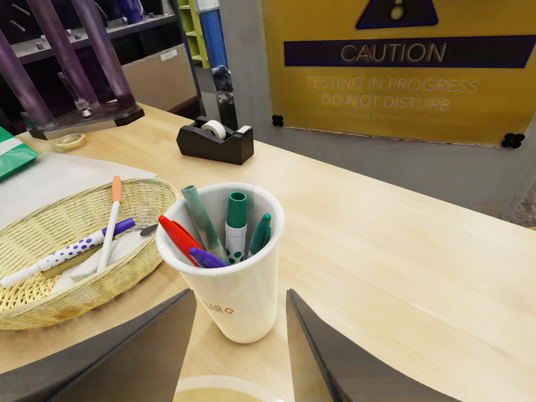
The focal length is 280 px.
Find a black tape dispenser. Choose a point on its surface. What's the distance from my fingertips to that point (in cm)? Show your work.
Where the fingertips would meet: at (240, 296), depth ≈ 11.8 cm
Black tape dispenser: at (224, 144), depth ≈ 48.8 cm
Forward = object depth - fingertip depth = 48.8 - 11.8 = 37.0 cm
Right of the fingertips ≈ -6.4 cm
Down from the fingertips ≈ -13.7 cm
Straight-line distance = √(forward² + right² + down²) = √(37.0² + (-6.4)² + (-13.7)²) = 40.0 cm
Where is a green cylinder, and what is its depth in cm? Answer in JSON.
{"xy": [210, 233], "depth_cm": 23.0}
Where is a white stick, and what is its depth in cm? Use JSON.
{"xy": [106, 247], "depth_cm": 32.8}
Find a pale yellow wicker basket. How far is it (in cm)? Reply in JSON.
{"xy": [30, 316], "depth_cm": 25.6}
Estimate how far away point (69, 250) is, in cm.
33.3
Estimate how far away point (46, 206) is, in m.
0.354
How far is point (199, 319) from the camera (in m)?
0.289
